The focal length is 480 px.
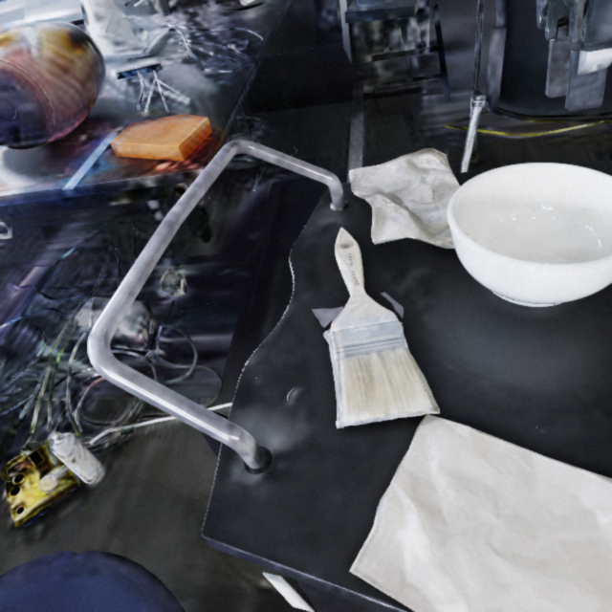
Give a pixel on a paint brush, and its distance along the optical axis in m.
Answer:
(391,378), 0.318 m

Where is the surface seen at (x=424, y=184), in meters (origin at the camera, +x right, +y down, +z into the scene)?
(0.119, -0.123, 0.490)

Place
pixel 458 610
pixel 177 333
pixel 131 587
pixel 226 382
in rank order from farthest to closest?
1. pixel 177 333
2. pixel 226 382
3. pixel 131 587
4. pixel 458 610

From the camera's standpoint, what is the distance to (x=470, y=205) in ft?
1.267

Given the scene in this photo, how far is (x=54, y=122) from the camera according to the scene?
103.5 centimetres

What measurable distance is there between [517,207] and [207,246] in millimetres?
1458

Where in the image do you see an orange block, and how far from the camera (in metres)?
[157,141], 0.968 metres

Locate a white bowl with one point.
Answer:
[552,242]

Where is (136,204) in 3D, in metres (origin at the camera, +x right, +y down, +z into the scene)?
(-0.721, -0.432, 2.059)

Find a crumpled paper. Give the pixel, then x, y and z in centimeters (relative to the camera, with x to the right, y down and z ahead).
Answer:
(407, 179), at (10.5, -13.1, 50.2)

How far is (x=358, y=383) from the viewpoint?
12.56 inches

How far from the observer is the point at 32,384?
1340mm

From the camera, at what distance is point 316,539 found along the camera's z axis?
0.264m

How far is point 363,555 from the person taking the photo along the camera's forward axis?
0.826ft

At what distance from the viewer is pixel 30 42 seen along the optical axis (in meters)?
1.007

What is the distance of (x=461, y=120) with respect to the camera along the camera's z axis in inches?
84.53

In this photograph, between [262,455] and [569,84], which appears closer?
[262,455]

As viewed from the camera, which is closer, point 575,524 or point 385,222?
point 575,524

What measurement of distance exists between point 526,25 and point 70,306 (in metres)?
1.538

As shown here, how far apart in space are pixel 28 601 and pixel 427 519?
0.477 metres

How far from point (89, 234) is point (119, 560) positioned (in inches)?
64.58
